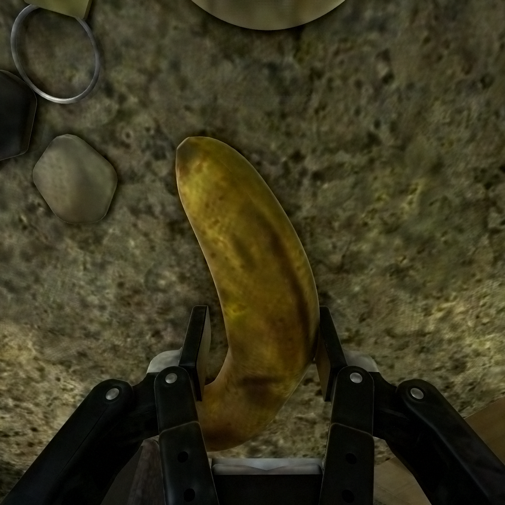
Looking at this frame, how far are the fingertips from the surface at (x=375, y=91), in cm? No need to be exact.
11 centimetres
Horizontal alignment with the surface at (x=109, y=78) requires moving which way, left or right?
Left
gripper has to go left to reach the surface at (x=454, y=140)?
No
